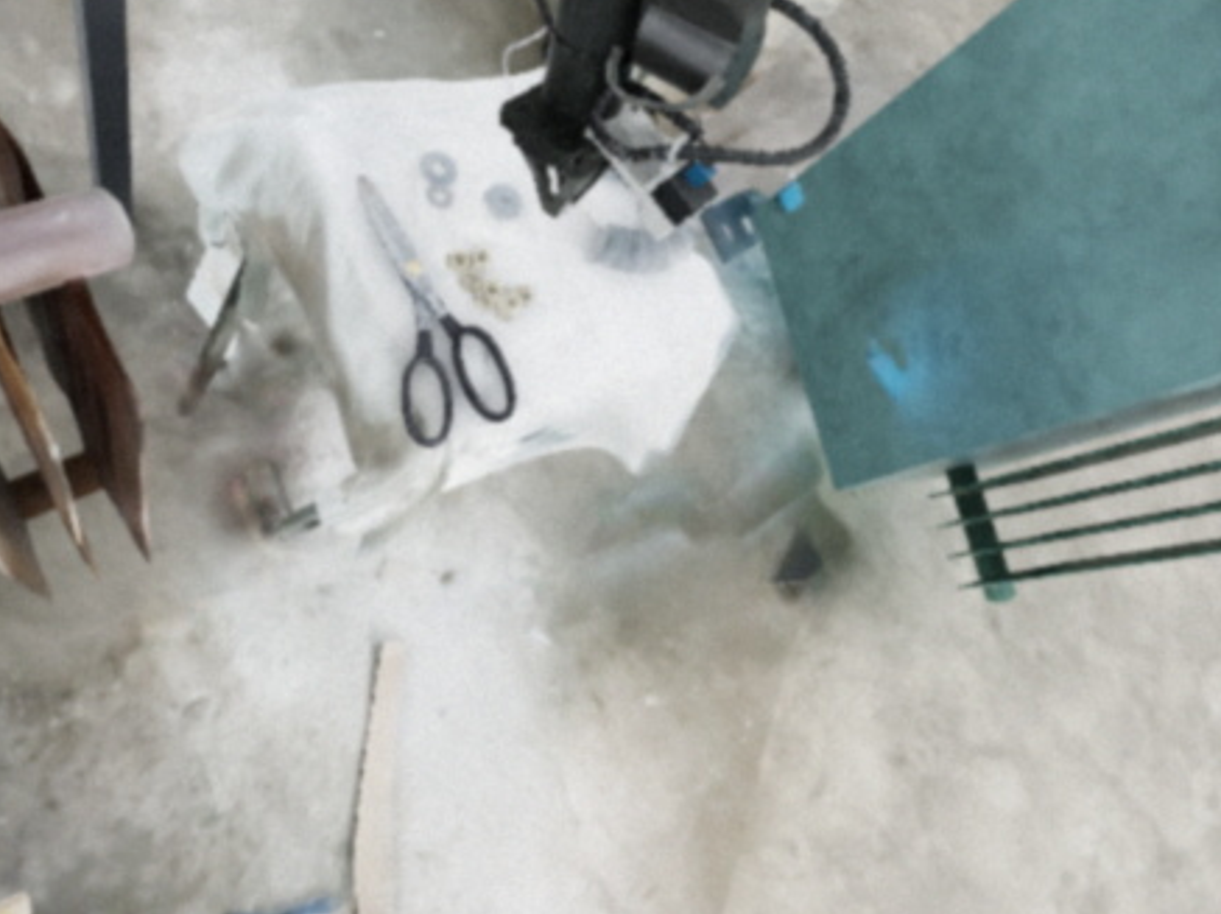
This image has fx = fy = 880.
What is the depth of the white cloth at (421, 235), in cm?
73.8
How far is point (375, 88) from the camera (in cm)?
74.4
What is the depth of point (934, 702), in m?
1.669
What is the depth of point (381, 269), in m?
0.696
